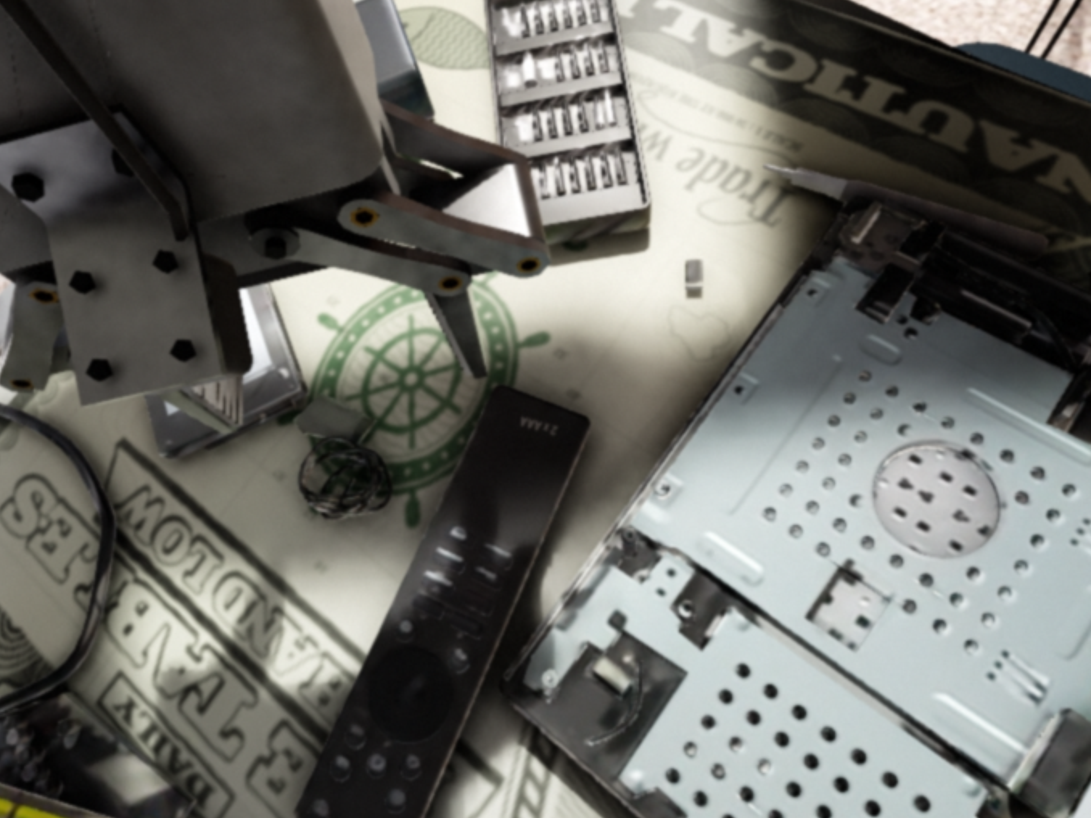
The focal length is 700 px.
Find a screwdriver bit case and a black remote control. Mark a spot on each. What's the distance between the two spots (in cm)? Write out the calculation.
Screwdriver bit case: pixel (567, 176), depth ~ 32.0 cm
Black remote control: pixel (436, 620), depth ~ 25.7 cm
Difference in the image plane ~ 19.0 cm
Depth difference = 32.0 - 25.7 = 6.3 cm
Total distance = sqrt(difference in the image plane**2 + depth difference**2) = sqrt(19.0**2 + 6.3**2) = 20.0 cm
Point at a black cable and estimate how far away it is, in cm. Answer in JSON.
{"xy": [107, 538], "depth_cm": 30.5}
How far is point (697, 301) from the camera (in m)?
0.298
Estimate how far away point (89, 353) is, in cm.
12.6
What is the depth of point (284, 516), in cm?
30.0
